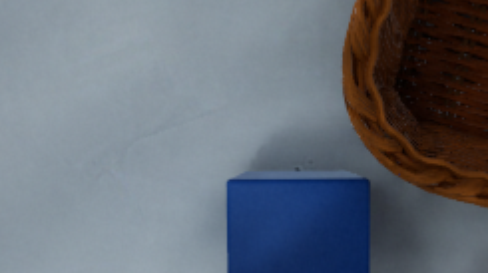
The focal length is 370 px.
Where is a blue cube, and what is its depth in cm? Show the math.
Location: (273, 228)
Edges: (227, 246), (370, 246)
Size in the image = 370 − 227 = 143 px
Actual size ≈ 4.8 cm
Distance from the camera = focal length × actual size ÷ size in the image = 370 × 4.8 ÷ 143 = 12.4 cm
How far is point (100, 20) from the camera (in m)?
0.169
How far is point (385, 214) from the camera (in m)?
0.173
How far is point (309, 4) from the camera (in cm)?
16.8
